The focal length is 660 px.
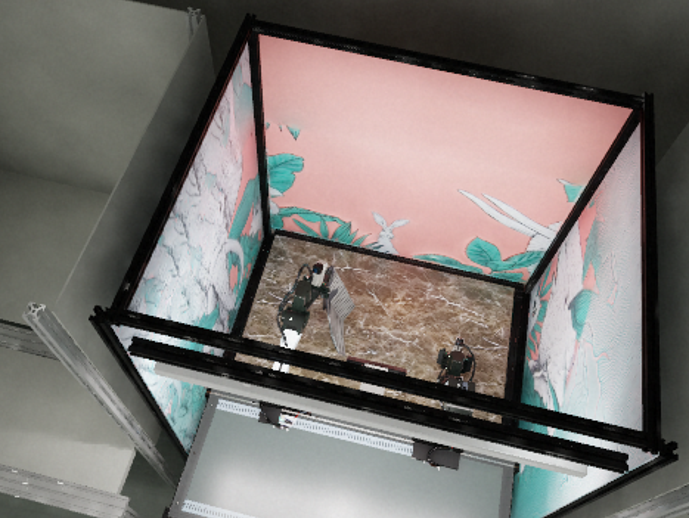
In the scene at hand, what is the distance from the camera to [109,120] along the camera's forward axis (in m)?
2.624

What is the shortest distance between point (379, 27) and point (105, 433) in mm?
2283

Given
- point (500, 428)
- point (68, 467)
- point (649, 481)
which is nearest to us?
point (500, 428)

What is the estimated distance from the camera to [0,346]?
2.692m

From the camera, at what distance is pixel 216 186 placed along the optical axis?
209.6cm

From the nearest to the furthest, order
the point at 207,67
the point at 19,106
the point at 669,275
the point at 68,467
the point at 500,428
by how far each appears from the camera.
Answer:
the point at 500,428 → the point at 669,275 → the point at 207,67 → the point at 68,467 → the point at 19,106

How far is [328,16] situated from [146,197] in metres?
1.808

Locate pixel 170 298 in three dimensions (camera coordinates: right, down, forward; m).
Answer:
(-0.501, 0.115, 1.894)

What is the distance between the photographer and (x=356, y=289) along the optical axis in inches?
113.45

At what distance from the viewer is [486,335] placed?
280.3 centimetres

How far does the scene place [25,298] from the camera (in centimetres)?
278.2

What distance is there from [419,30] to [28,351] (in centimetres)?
233.9

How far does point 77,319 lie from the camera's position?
5.445 ft

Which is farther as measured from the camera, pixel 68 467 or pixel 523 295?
pixel 523 295

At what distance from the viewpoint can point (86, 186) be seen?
10.197ft

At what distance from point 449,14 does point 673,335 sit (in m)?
2.020

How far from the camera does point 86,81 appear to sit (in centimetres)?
245.5

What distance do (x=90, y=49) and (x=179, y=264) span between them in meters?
0.945

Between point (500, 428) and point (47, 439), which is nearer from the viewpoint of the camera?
point (500, 428)

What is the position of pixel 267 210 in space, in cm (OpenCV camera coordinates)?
(-33.5, -21.3, 287.0)

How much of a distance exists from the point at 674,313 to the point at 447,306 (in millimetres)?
1164

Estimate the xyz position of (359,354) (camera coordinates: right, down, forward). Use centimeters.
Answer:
(6.1, 39.8, 273.0)

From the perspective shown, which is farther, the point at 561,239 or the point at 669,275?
the point at 561,239
